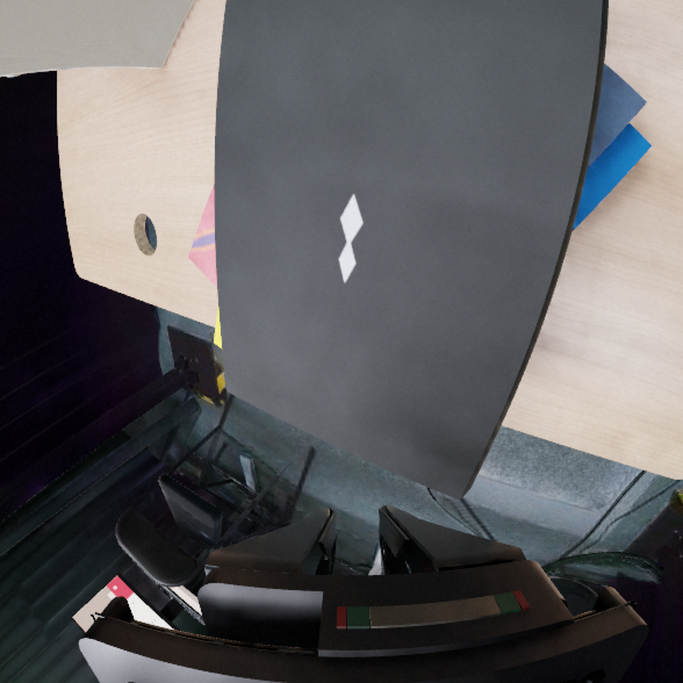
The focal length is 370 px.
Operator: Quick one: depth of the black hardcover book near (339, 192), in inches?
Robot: 5.1 in
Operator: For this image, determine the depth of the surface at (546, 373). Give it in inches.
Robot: 8.3 in
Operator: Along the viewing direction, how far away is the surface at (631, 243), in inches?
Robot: 6.1 in
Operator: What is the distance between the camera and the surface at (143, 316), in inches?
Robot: 62.4 in
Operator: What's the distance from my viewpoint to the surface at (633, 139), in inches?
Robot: 4.5 in
